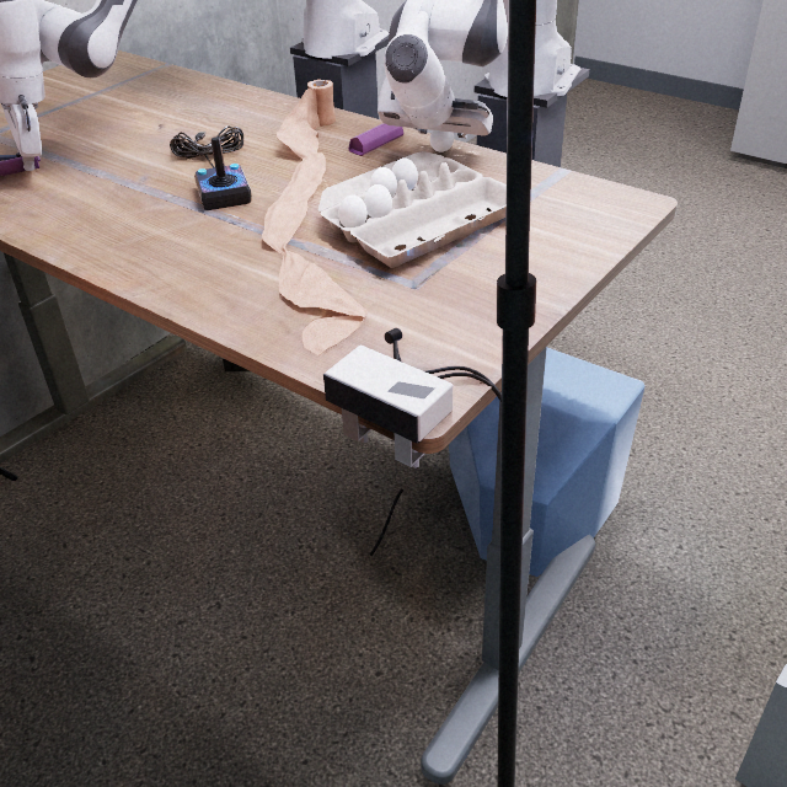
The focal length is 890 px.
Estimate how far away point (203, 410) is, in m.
2.435
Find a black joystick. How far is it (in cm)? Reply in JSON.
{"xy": [217, 185], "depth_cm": 150.2}
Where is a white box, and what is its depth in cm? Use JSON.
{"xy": [386, 395], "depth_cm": 104.2}
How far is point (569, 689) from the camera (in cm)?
174.1
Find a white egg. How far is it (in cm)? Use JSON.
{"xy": [374, 205], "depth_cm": 139.4}
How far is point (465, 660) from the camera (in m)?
1.798
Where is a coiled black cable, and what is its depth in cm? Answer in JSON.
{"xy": [189, 145], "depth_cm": 165.9}
